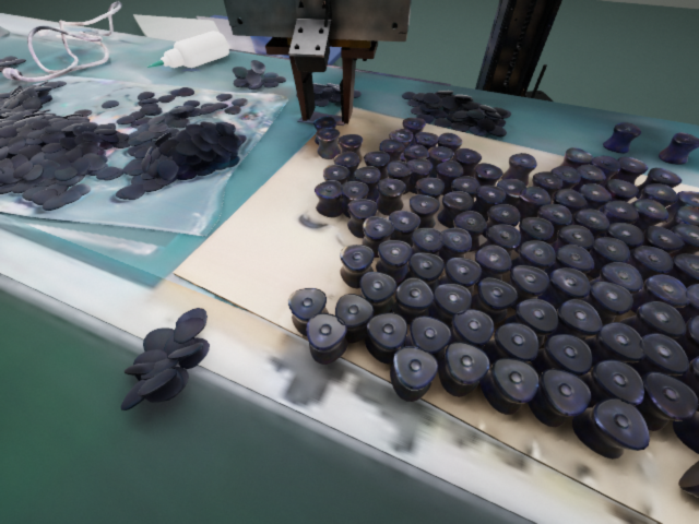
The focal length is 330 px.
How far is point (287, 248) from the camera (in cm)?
25.4
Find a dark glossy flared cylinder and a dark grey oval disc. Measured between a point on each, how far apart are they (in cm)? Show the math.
Dark glossy flared cylinder: at (360, 191), depth ≈ 26.4 cm
Dark grey oval disc: at (138, 147), depth ≈ 34.1 cm
Difference in the image plane ≈ 23.4 cm
Depth difference = 34.1 - 26.4 = 7.7 cm
Distance = √(difference in the image plane² + depth difference²) = √(23.4² + 7.7²) = 24.6 cm
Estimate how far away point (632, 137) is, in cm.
32.4
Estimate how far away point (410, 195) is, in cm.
29.2
